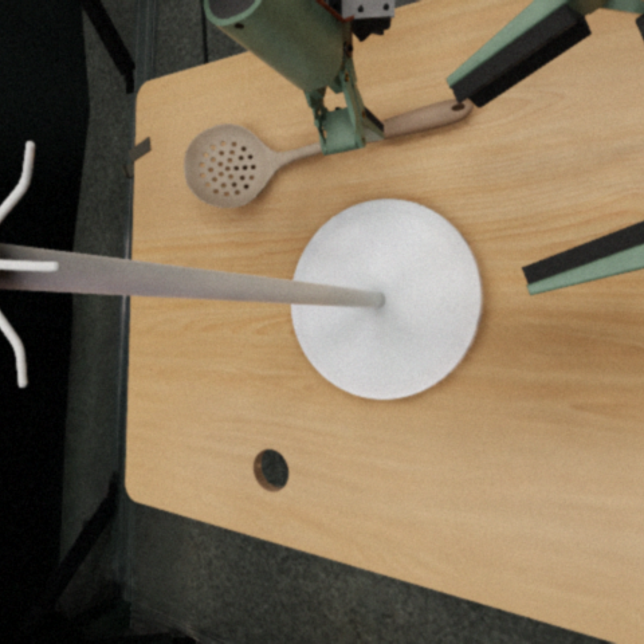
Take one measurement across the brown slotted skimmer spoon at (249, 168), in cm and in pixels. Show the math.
Actual size ≈ 8.6 cm
Opposite edges: (241, 206), (256, 137)
Apparent size = √((256 - 241)² + (206 - 137)²) = 71 px
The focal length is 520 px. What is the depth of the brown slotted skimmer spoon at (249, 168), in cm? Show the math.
Depth = focal length · actual size / apparent size = 520 · 8.6 / 71 = 63.0 cm
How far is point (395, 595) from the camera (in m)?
1.170
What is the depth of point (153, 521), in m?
1.558
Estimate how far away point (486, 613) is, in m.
1.069
